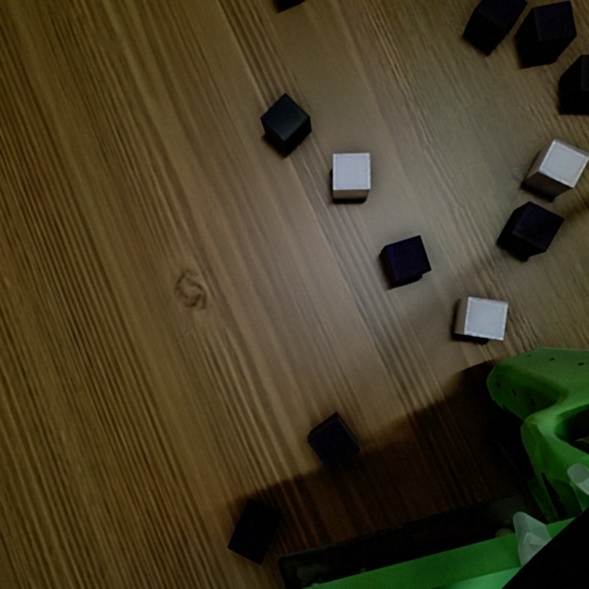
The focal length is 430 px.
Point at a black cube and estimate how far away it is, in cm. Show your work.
Location: (262, 529)
Endpoints: (237, 524), (272, 539)
Apparent size = √((272 - 237)² + (539 - 524)²) = 38 px
True size ≈ 1.1 cm
Distance = focal length · true size / apparent size = 430 · 1.1 / 38 = 12.4 cm
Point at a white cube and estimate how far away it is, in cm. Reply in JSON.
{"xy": [561, 157], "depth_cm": 12.2}
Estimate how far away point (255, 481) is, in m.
0.14
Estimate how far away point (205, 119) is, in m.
0.14
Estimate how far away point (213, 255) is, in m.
0.14
